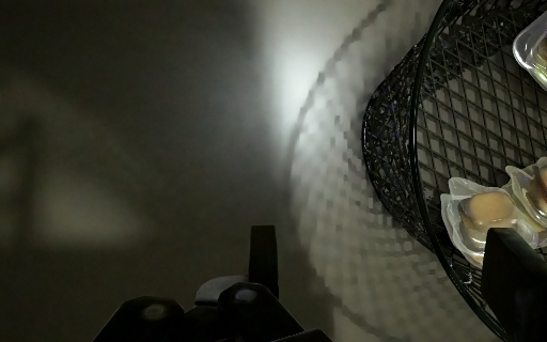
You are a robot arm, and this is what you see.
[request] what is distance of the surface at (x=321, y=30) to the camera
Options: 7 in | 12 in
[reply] 12 in
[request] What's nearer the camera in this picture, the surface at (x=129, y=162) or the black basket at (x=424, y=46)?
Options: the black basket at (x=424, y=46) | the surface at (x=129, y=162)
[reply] the black basket at (x=424, y=46)
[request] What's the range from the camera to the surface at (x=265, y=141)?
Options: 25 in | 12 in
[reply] 12 in
